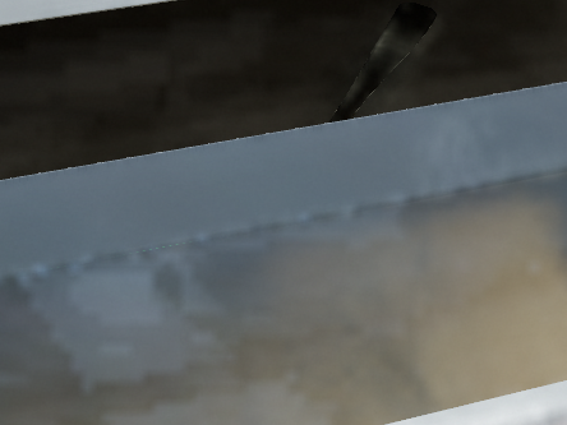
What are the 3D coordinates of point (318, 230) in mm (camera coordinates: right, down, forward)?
(5, 3, 94)

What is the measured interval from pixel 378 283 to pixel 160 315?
41 millimetres

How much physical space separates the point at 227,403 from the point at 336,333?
0.121 ft

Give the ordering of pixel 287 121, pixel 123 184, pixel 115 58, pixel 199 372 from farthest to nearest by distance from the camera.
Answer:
pixel 115 58 → pixel 287 121 → pixel 199 372 → pixel 123 184

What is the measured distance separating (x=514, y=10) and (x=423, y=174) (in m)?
0.259

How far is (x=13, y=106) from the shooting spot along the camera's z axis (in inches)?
10.39

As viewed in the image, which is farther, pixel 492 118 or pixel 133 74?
pixel 133 74

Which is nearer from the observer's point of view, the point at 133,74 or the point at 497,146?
the point at 497,146

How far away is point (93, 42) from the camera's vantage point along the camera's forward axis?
0.293m

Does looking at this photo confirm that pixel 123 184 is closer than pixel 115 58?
Yes

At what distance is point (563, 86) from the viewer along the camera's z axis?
0.111 metres

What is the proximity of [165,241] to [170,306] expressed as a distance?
0.060ft

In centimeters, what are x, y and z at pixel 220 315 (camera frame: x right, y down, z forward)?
(-1.2, 1.9, 10.8)

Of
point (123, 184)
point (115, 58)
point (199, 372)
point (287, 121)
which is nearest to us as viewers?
point (123, 184)

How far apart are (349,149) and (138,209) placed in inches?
1.39

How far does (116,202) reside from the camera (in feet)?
0.298

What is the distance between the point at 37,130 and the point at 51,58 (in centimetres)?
4.8

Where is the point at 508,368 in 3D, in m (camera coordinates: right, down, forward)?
(0.067, 0.047, 0.179)

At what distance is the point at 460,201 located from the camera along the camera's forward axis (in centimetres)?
9.8

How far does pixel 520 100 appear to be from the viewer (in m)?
0.108

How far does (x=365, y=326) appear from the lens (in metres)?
0.128

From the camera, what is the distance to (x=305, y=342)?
0.416 ft

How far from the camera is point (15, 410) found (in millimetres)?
116
